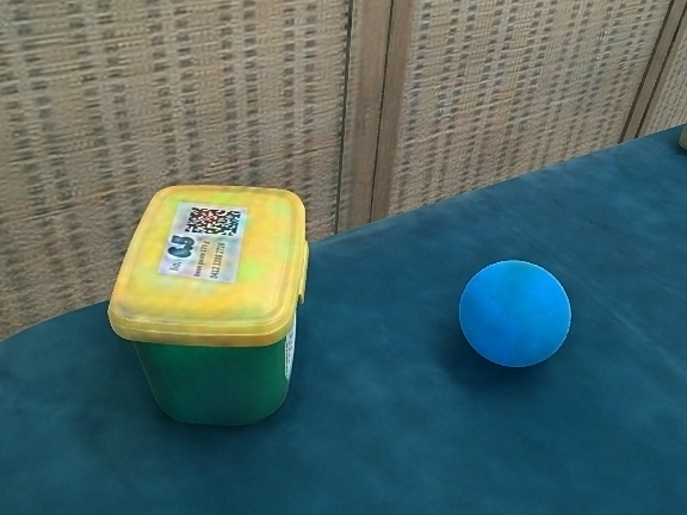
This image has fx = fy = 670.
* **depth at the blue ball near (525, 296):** 30.0 cm
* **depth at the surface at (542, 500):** 27.6 cm
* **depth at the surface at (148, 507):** 26.1 cm
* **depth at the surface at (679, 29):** 95.6 cm
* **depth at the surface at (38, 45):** 53.6 cm
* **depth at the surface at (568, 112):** 94.2 cm
